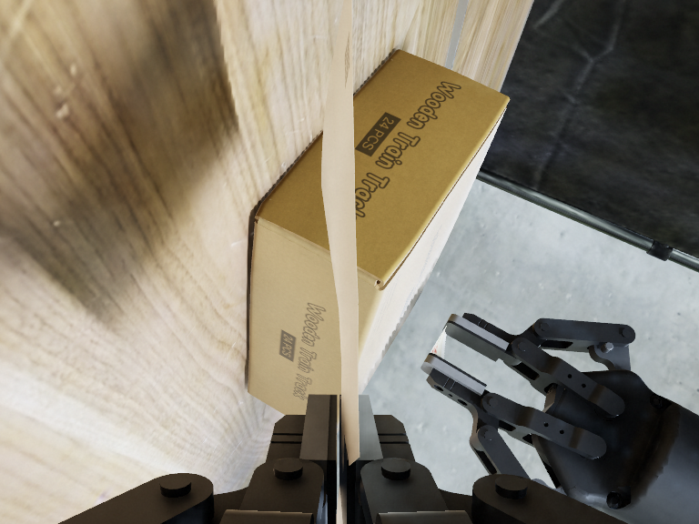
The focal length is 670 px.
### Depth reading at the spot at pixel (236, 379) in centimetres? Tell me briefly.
Approximately 43.4 cm.

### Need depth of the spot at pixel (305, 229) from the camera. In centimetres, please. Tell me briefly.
Estimated at 29.8 cm.

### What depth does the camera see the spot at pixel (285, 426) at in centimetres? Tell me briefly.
About 14.6 cm from the camera.

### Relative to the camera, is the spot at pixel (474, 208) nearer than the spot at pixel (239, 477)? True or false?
False

